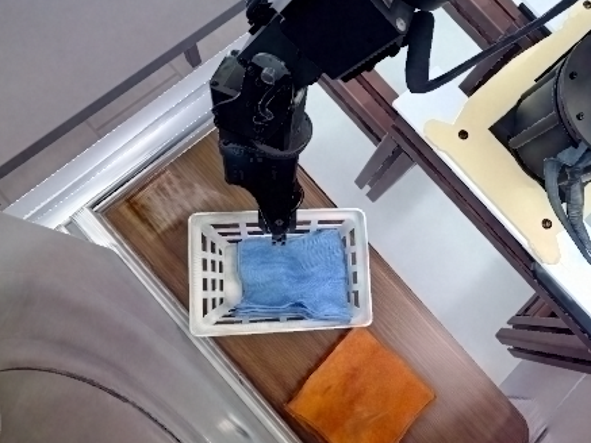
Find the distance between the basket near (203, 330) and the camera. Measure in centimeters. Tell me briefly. 34.8cm, roughly.
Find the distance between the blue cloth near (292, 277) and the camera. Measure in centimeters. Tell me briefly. 40.2cm, roughly.
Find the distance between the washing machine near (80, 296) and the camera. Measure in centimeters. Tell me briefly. 23.0cm, roughly.
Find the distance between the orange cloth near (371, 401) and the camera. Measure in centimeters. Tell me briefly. 37.7cm, roughly.
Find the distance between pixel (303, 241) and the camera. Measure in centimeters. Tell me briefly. 39.8cm, roughly.
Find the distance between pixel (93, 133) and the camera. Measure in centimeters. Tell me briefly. 132.4cm, roughly.
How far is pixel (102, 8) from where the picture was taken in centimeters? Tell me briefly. Looks like 59.5cm.
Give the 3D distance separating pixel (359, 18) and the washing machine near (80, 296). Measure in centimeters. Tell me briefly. Looks like 19.3cm.
